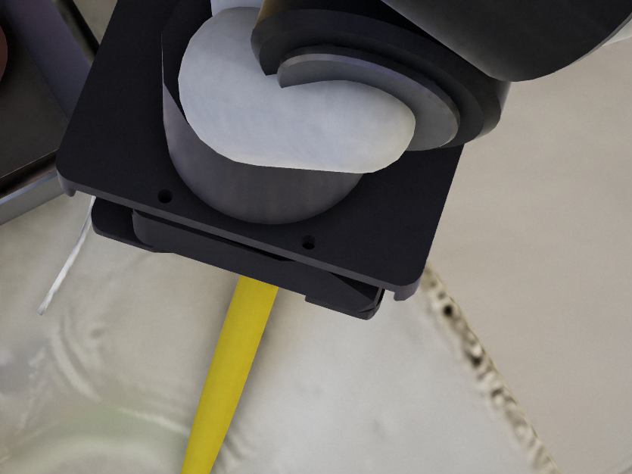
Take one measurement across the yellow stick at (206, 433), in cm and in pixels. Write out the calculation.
Real span ≈ 1.1 cm
Edge pixels: (191, 428), (223, 439)
Span in the image = sqrt((223 - 191)^2 + (439 - 428)^2) = 34 px
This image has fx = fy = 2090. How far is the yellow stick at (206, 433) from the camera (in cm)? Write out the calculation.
Distance = focal length * real span / span in the image = 2090 * 1.1 / 34 = 67.6 cm
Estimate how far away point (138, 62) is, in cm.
56.4
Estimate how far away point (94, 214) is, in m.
0.580
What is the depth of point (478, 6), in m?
0.396
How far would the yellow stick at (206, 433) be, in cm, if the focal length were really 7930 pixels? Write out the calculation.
Distance = focal length * real span / span in the image = 7930 * 1.1 / 34 = 256.6 cm
